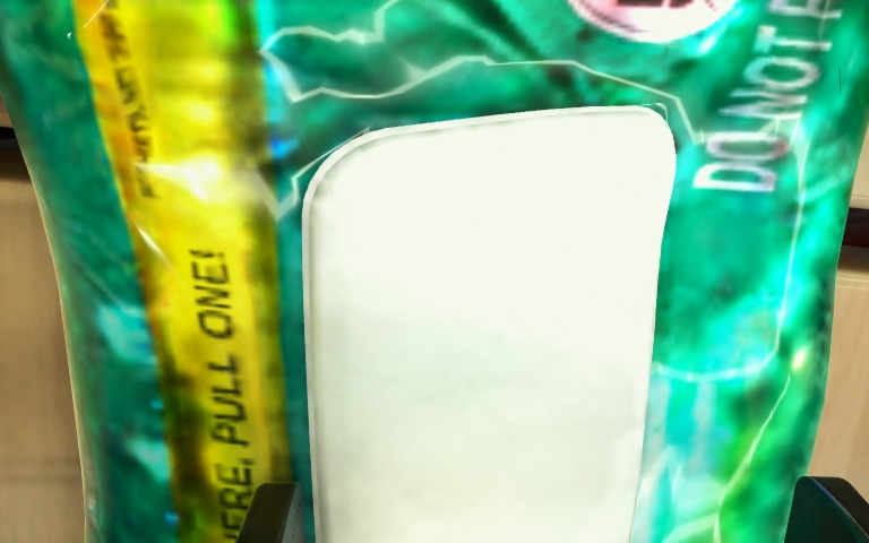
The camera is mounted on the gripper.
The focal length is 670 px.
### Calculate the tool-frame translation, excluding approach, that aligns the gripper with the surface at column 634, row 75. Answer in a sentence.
Move 1.4 cm right and 7.3 cm up.

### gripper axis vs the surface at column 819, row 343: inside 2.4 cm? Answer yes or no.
No

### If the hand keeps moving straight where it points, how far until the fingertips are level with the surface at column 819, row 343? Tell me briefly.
Estimated 1.0 cm.

